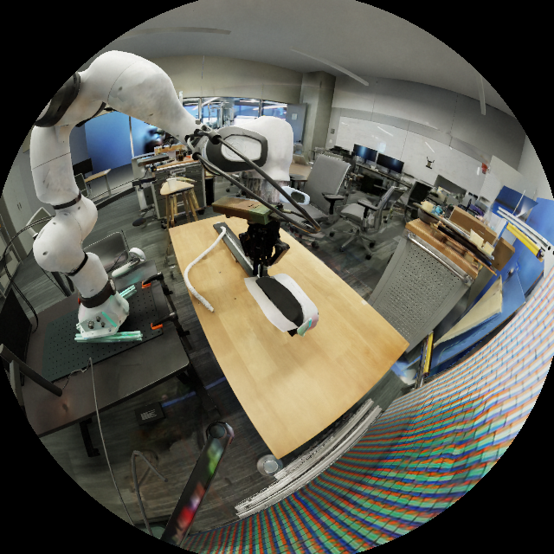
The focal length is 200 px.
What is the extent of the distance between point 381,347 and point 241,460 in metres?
0.98

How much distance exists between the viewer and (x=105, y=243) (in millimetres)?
1156

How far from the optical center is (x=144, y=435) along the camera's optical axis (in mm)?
734

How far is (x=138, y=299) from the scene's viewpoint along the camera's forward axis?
0.63 m

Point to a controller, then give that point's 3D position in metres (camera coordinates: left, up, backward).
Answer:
[133,260], at (0.668, 0.079, -0.755)

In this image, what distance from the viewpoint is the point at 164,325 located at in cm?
58.2

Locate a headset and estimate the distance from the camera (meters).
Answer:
[286,308], 0.398 meters

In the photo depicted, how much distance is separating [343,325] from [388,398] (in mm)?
976

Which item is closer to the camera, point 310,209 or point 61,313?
point 61,313

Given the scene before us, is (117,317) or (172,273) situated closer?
(117,317)

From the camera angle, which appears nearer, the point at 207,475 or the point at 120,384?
the point at 207,475

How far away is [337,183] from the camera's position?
174.7cm

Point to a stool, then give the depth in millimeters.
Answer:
(184, 185), 1674 millimeters

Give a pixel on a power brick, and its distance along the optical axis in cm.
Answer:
(156, 413), 84.2 cm

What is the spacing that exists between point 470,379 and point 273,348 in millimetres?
732

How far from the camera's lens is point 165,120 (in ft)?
0.87

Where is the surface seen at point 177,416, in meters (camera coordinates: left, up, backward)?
(0.603, -0.851, -0.890)

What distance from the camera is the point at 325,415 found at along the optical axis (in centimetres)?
42.9

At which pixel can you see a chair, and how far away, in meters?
[380, 217], 1.924 meters

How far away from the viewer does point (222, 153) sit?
0.900 feet

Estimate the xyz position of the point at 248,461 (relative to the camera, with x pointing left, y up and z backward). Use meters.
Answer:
(0.162, -1.030, -0.756)

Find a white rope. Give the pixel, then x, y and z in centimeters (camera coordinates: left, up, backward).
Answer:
[191,290], at (31.9, -5.0, -69.5)

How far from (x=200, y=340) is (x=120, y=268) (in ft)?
2.65
